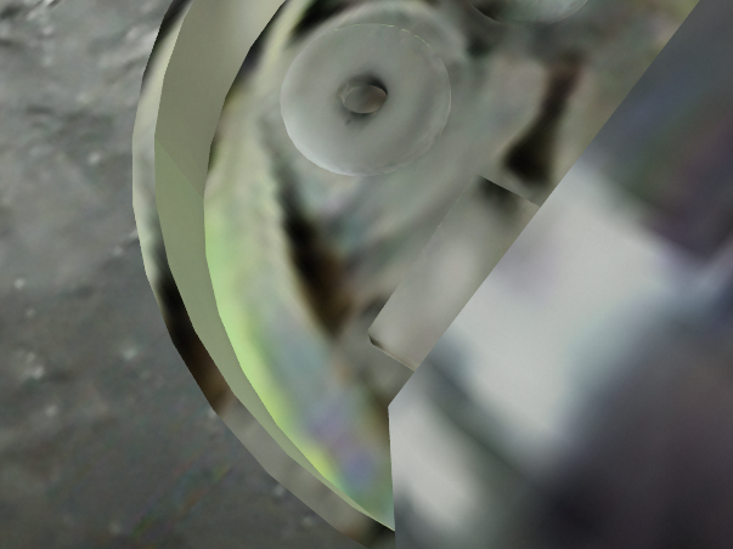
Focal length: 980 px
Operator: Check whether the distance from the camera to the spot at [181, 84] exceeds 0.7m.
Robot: No.
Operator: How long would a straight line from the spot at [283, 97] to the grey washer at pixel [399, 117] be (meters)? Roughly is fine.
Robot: 0.04m.
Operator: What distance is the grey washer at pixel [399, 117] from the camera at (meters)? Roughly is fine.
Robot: 0.29m.
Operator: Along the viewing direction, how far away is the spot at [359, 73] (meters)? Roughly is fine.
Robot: 0.30m.
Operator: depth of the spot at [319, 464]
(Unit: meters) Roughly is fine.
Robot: 0.26m.
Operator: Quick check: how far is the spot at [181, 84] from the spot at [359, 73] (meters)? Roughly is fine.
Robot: 0.05m.
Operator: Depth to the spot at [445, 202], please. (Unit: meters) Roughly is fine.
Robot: 0.29m.
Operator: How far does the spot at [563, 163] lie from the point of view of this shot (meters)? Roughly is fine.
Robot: 0.29m.
